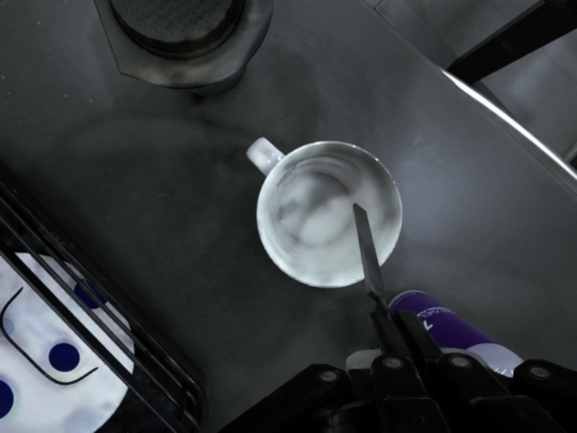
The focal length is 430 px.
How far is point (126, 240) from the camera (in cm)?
36.1
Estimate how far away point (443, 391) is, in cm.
11.6
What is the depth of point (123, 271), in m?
0.362
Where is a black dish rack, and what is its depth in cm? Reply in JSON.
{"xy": [175, 379], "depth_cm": 32.3}
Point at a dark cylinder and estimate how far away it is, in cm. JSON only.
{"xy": [232, 65], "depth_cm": 23.9}
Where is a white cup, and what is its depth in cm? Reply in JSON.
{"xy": [290, 222], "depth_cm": 35.3}
